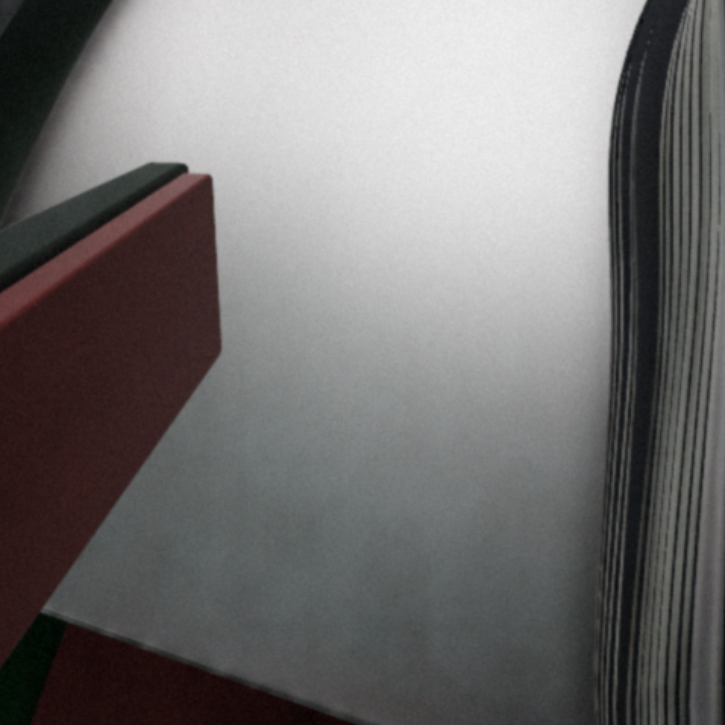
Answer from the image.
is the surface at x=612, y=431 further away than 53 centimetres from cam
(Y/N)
N
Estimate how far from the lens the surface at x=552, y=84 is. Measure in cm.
23.8 centimetres
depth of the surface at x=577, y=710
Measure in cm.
22.2 centimetres
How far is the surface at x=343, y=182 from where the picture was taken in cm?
24.2 centimetres
